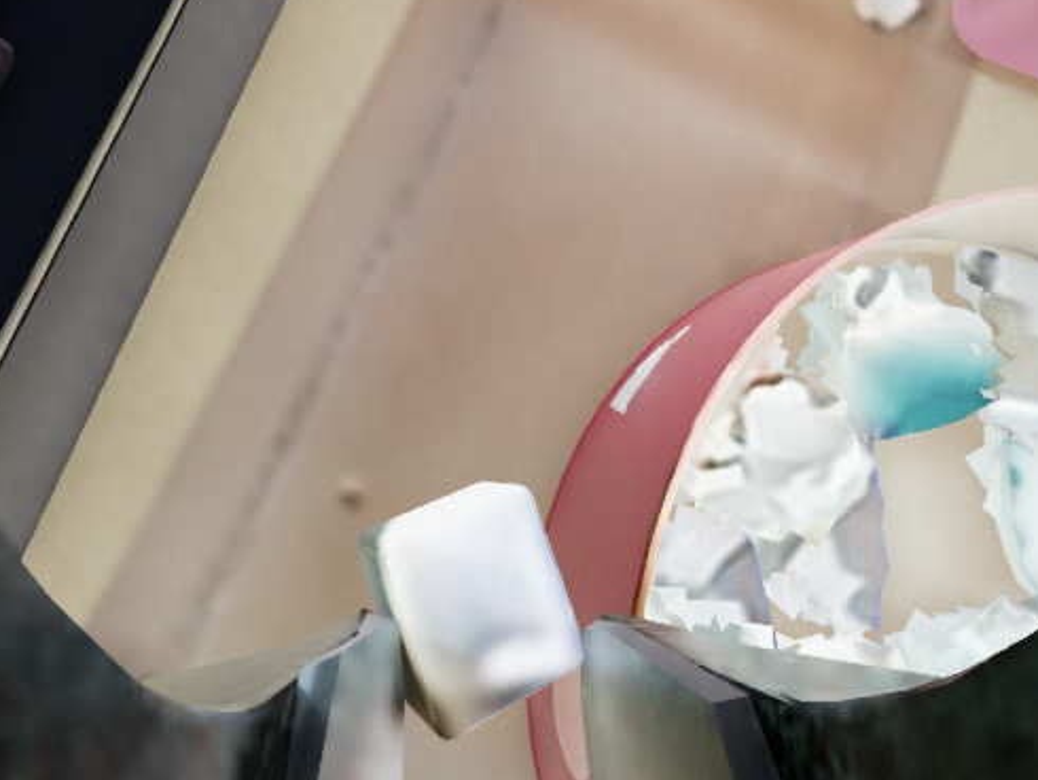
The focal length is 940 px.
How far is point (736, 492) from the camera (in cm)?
26.4
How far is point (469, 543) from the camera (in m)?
0.104
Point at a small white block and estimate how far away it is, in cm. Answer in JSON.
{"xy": [437, 562], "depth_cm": 10.3}
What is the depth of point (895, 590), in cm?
30.5
